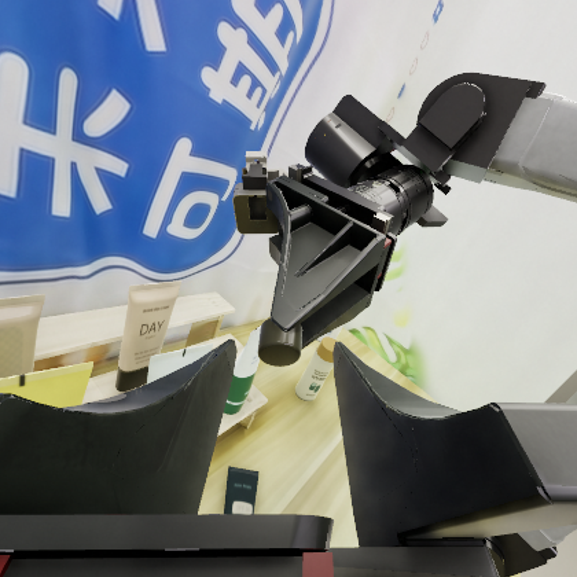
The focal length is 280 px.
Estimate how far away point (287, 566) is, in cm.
2.5
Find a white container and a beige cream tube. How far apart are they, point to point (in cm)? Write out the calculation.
White container: pixel (315, 374), depth ≈ 44.6 cm
Beige cream tube: pixel (153, 319), depth ≈ 24.7 cm
Offset in the image plane ≈ 18.8 cm
Depth offset = 44.6 − 24.7 = 19.9 cm
Total distance = √(offset in the image plane² + depth offset²) = √(18.8² + 19.9²) = 27.4 cm
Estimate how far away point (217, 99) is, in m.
0.288
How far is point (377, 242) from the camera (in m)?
0.156
